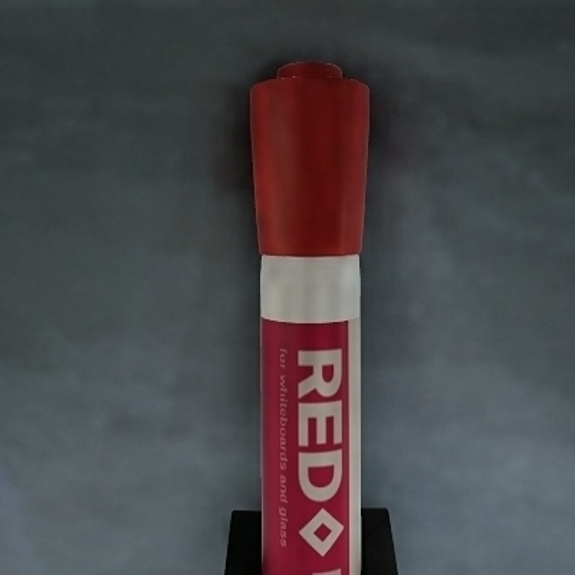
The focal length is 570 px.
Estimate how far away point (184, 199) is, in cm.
9.7
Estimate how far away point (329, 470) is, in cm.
8.8
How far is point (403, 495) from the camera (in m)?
0.12
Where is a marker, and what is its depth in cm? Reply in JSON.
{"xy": [302, 296], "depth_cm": 8.5}
